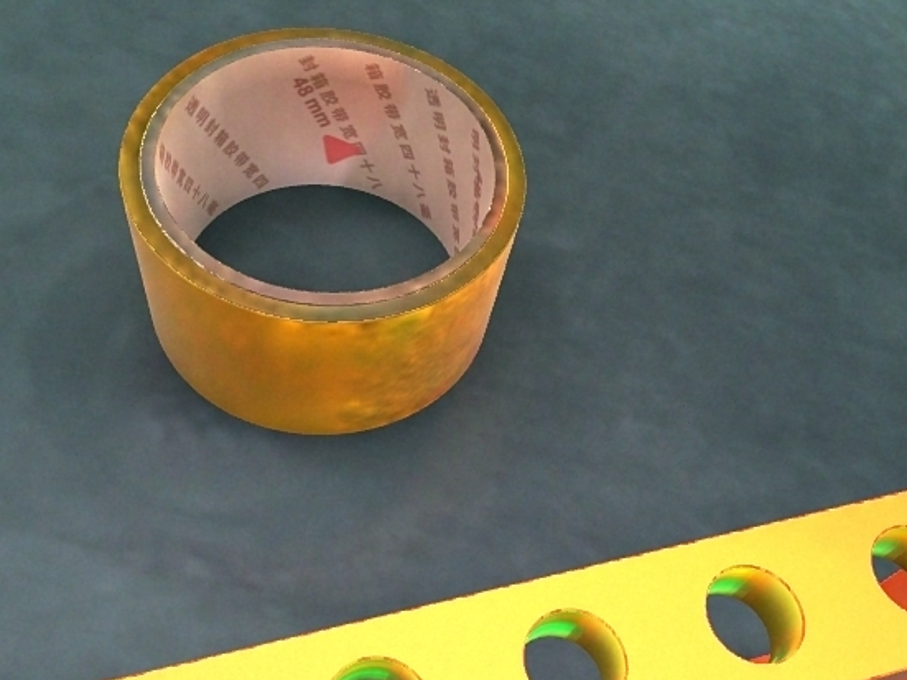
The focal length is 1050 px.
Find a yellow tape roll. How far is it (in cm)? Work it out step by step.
Location: (466, 150)
Edge pixels: (285, 28), (383, 426)
Apparent size = √((383 − 285)² + (426 − 28)²) = 410 px
Actual size ≈ 9.9 cm
Depth = focal length × actual size / apparent size = 1050 × 9.9 / 410 = 25.4 cm
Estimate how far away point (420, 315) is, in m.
0.218
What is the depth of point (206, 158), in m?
0.264
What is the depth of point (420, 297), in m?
0.217
